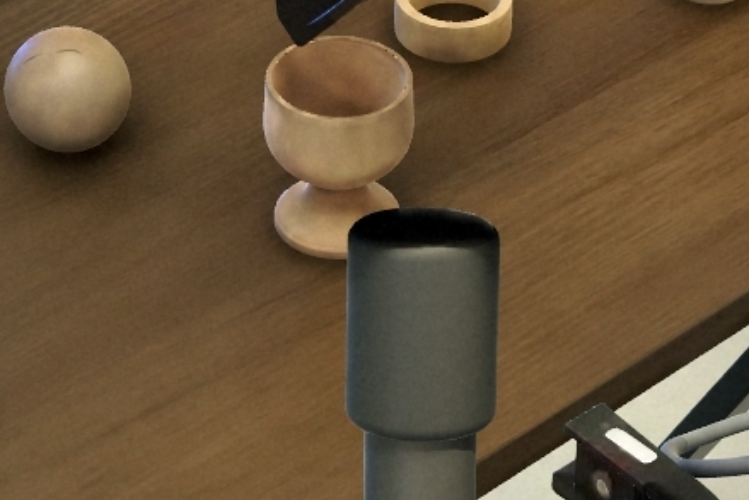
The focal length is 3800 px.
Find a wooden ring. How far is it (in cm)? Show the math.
Location: (483, 34)
Edges: (394, 12), (511, 12)
Apparent size = 511 − 394 = 117 px
Actual size ≈ 4.0 cm
Depth = focal length × actual size / apparent size = 3800 × 4.0 / 117 = 129.9 cm
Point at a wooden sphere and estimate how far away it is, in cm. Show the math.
Location: (81, 99)
Edges: (67, 27), (67, 151)
Apparent size = 151 − 27 = 124 px
Actual size ≈ 4.0 cm
Depth = focal length × actual size / apparent size = 3800 × 4.0 / 124 = 122.6 cm
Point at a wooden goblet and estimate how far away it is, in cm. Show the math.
Location: (347, 94)
Edges: (338, 35), (338, 259)
Apparent size = 259 − 35 = 224 px
Actual size ≈ 7.1 cm
Depth = focal length × actual size / apparent size = 3800 × 7.1 / 224 = 120.4 cm
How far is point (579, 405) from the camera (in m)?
1.169
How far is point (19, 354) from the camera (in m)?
1.173
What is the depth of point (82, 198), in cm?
123.7
